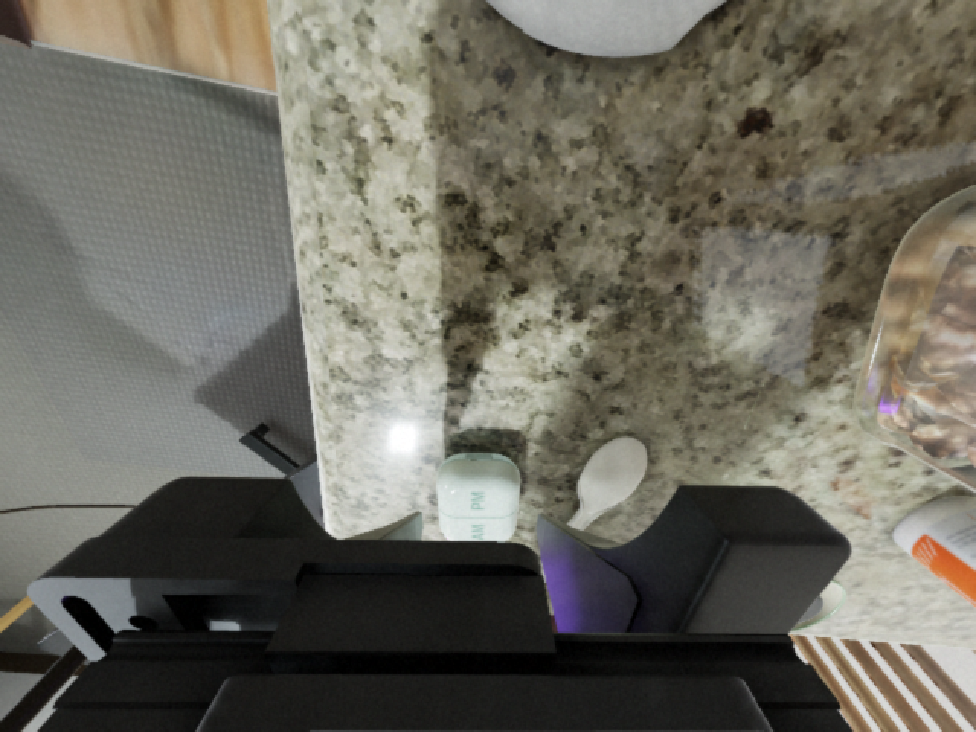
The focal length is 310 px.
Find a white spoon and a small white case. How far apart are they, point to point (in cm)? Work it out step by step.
White spoon: pixel (612, 464), depth: about 16.3 cm
Small white case: pixel (484, 508), depth: about 16.0 cm
Gap in the image plane: about 7.2 cm
Depth gap = 16.3 - 16.0 = 0.3 cm
Straight-line distance = sqrt(gap in the image plane^2 + depth gap^2) = sqrt(7.2^2 + 0.3^2) = 7.2 cm
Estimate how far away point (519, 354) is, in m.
0.145
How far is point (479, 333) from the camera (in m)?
0.140
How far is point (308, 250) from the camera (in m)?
0.124
